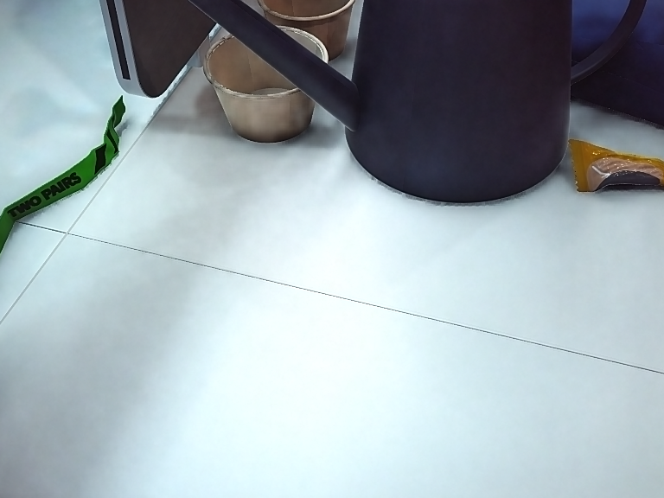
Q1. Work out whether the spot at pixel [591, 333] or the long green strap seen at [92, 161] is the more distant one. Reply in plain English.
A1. The long green strap seen at [92, 161] is farther.

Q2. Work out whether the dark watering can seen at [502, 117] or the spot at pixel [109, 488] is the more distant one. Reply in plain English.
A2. The dark watering can seen at [502, 117] is farther.

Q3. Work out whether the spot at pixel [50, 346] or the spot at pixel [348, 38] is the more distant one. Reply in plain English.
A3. The spot at pixel [348, 38] is farther.

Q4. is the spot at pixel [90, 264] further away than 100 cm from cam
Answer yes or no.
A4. no

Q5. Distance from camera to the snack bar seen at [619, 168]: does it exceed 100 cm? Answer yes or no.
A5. no

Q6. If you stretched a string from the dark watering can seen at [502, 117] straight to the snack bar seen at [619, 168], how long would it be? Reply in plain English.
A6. I get 9.3 cm.

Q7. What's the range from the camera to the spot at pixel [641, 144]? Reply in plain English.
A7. About 62.4 cm.

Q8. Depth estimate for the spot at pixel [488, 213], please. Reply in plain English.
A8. Close to 58.1 cm.

